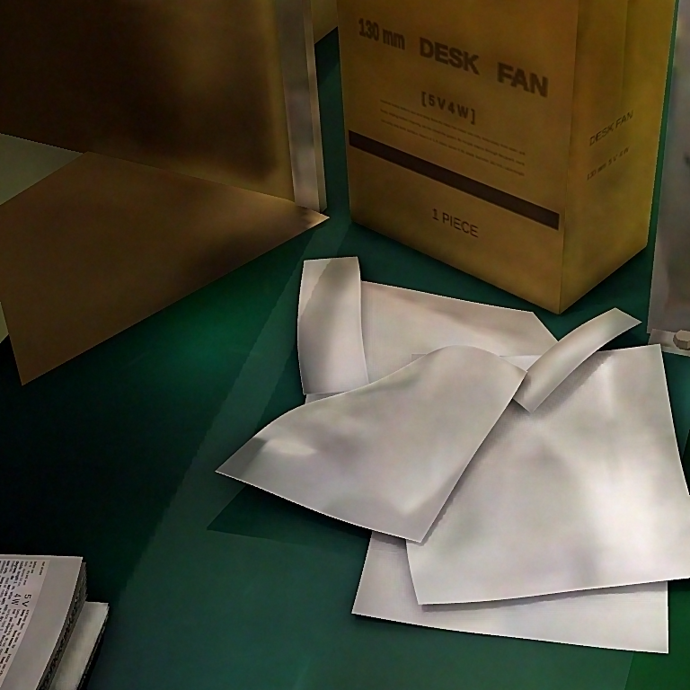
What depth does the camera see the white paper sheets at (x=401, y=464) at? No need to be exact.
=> 0.60 meters
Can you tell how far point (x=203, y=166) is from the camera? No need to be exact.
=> 0.86 meters
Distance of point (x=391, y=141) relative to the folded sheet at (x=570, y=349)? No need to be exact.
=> 0.18 meters
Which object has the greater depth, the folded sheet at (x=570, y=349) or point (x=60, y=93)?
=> point (x=60, y=93)
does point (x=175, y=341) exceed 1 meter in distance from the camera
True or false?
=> false
